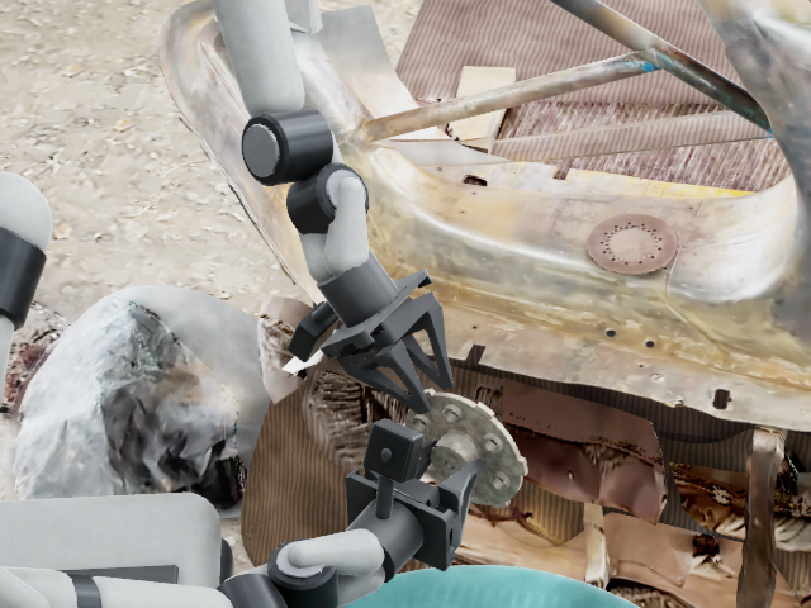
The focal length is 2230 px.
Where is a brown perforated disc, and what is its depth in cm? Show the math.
Pixel: (631, 241)
Endpoints: (587, 244), (678, 244)
Span in pixels = 678 − 587 = 91 px
Physical span ≈ 9.4 cm
Distance from the camera = focal length × physical span / span in pixels = 2230 × 9.4 / 91 = 230.4 cm
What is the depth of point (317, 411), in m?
2.440
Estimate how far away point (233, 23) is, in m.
1.920
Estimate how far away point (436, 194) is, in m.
2.390
